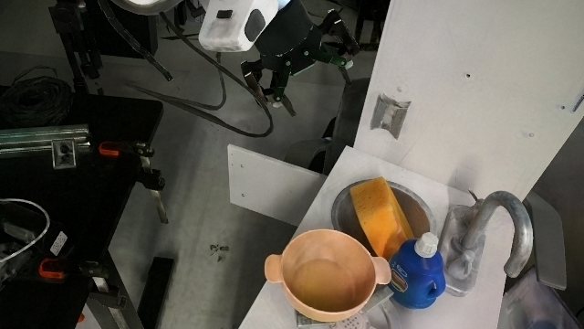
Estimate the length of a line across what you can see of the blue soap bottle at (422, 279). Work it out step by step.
True size: about 7.6 cm
Endpoints: (389, 260), (443, 291)
Apparent size = sqrt((443 - 389)^2 + (291 - 260)^2) = 62 px
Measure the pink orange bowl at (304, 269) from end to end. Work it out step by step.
True size: about 12.1 cm
Endpoints: (295, 237), (362, 306)
Apparent size = sqrt((362 - 295)^2 + (306 - 237)^2) = 96 px
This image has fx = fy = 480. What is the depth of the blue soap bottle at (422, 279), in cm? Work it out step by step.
Depth = focal length * true size / apparent size = 480 * 7.6 / 62 = 58.8 cm
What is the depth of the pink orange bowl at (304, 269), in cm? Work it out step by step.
Depth = focal length * true size / apparent size = 480 * 12.1 / 96 = 60.5 cm
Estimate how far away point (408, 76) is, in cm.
69.6
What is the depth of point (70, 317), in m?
0.720
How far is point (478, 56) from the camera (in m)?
0.629
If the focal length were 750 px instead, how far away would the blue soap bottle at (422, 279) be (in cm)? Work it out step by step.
Depth = focal length * true size / apparent size = 750 * 7.6 / 62 = 91.9 cm
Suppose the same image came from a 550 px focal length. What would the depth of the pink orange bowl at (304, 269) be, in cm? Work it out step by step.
Depth = focal length * true size / apparent size = 550 * 12.1 / 96 = 69.3 cm
